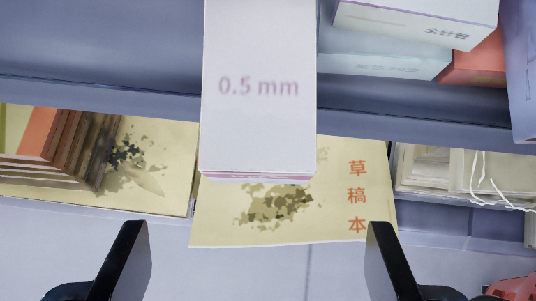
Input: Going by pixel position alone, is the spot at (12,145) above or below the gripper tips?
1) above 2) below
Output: 1
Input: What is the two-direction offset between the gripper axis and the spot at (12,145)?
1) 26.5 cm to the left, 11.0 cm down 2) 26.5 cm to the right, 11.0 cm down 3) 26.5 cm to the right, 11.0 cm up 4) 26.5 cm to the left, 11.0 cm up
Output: 1
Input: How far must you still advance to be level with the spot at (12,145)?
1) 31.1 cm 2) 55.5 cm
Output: 1
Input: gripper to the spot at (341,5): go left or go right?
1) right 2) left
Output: 1
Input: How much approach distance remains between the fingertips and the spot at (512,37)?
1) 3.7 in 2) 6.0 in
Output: 1
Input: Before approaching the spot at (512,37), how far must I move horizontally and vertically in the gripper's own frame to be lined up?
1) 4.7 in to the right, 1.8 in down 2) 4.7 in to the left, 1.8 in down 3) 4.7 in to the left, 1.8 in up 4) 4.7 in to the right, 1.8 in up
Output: 4
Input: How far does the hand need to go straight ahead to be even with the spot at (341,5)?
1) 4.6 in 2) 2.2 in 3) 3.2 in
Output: 3
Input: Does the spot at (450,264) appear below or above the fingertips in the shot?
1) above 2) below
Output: 2
